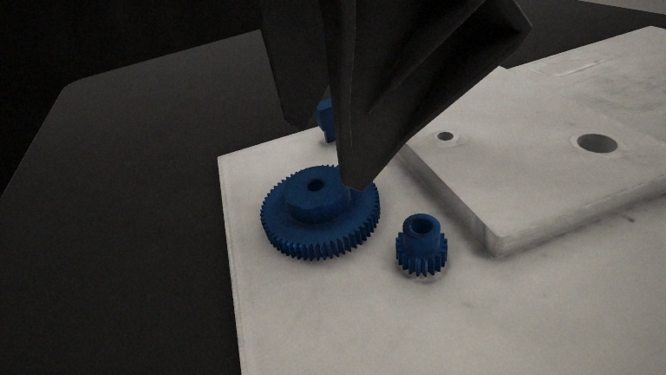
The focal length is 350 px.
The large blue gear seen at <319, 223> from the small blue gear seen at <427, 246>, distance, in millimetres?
Around 53 mm
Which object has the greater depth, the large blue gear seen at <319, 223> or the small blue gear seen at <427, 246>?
The large blue gear
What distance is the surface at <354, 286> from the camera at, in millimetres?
Around 151 mm
